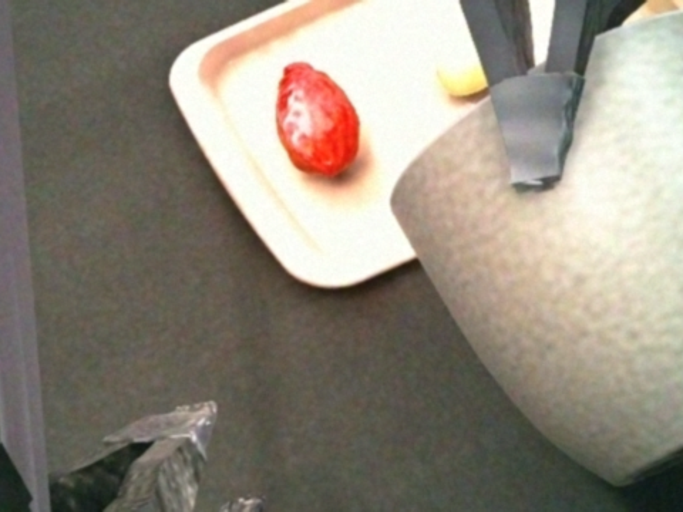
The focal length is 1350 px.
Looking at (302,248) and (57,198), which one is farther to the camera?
(57,198)

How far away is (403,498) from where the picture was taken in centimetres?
47.9

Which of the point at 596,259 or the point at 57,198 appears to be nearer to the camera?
the point at 596,259

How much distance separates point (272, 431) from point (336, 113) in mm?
133

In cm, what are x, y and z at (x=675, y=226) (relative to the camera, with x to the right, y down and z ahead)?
(9.0, -0.8, 36.6)

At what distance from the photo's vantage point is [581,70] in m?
0.365

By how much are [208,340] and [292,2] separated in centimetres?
17.4

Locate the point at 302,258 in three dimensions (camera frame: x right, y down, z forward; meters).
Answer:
(-0.015, 0.001, 0.527)

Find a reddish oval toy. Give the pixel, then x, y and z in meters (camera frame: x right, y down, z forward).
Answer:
(309, 140), at (-0.013, -0.046, 0.539)

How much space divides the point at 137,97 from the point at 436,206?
0.239m

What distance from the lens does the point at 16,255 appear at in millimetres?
358

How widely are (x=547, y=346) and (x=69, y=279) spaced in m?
0.234

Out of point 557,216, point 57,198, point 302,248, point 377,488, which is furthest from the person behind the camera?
point 57,198

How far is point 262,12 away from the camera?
60.8cm

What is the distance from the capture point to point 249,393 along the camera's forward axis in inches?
19.99

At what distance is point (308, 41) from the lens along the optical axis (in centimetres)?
60.9

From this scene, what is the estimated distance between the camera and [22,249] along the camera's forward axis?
35.9cm

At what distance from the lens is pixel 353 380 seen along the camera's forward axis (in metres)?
0.508
